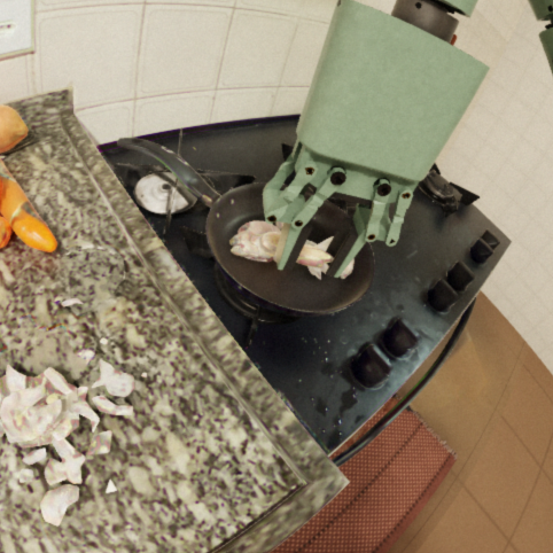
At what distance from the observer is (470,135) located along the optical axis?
1.60 metres

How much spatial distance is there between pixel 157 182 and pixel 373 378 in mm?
345

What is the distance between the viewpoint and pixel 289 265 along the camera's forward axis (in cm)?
28.8

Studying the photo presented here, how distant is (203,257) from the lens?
0.40m

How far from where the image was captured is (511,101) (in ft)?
4.44

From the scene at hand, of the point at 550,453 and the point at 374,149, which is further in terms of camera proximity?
the point at 550,453

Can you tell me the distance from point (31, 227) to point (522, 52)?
2023mm

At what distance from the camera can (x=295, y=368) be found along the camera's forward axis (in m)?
0.34

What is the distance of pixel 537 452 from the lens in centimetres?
125.8

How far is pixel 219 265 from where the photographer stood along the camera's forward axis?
0.31m

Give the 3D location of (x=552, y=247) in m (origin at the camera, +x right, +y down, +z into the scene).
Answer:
(1.483, -0.144, 1.469)

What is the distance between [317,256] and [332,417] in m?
0.16

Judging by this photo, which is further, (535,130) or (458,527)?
(535,130)

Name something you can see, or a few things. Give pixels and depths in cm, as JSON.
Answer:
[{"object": "garlic skin", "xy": [17, 400], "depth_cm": 16.7}, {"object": "black gas stove knob", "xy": [403, 347], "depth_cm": 38.1}, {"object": "orange carrot", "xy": [37, 230], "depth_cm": 23.9}]

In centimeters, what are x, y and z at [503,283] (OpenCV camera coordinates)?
(133.6, 4.9, 176.7)

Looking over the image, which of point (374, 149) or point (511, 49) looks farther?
point (511, 49)

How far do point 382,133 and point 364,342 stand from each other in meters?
0.26

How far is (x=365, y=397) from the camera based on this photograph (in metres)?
0.34
